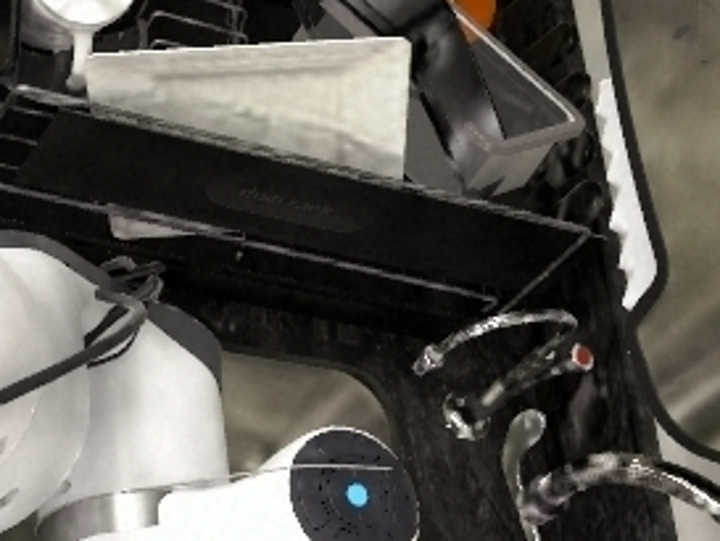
> The surface at 336,159 farther than the surface at 77,312 by?
374mm
> Tell me the distance from the viewpoint to the faucet handle at 523,434.
1165mm
> Out of the surface at 104,439 and the surface at 412,201, which one is the farther away?
the surface at 412,201
> Check whether the distance from the camera to the surface at 457,252 is below 600mm. (Y/N)
N
